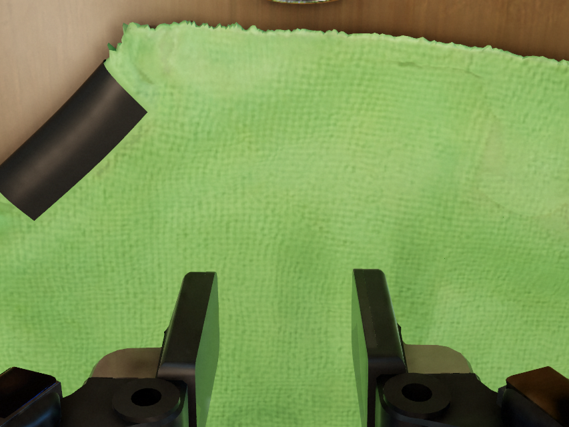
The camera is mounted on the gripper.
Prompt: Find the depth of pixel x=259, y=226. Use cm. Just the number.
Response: 22.2

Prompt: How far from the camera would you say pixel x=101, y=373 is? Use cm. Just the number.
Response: 12.6

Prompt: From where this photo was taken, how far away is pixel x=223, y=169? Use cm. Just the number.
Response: 21.2

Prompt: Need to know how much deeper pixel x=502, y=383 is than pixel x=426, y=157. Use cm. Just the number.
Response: 3.5

